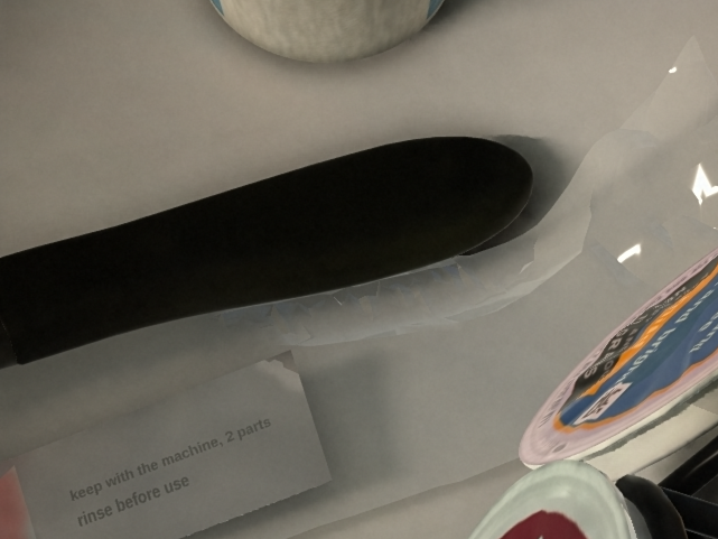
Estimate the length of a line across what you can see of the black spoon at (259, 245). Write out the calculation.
Real size ≈ 2.5 cm
Opposite edges: (243, 186), (275, 301)
Size in pixels = sqrt((275 - 243)^2 + (301 - 186)^2) = 119 px
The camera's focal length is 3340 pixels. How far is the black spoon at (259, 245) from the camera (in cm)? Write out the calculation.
Distance from the camera = focal length * real size / size in pixels = 3340 * 2.5 / 119 = 70.2 cm
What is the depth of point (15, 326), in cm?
64.7
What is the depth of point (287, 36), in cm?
71.2
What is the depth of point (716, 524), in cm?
31.6
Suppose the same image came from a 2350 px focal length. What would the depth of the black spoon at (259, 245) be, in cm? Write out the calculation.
Distance from the camera = focal length * real size / size in pixels = 2350 * 2.5 / 119 = 49.4 cm
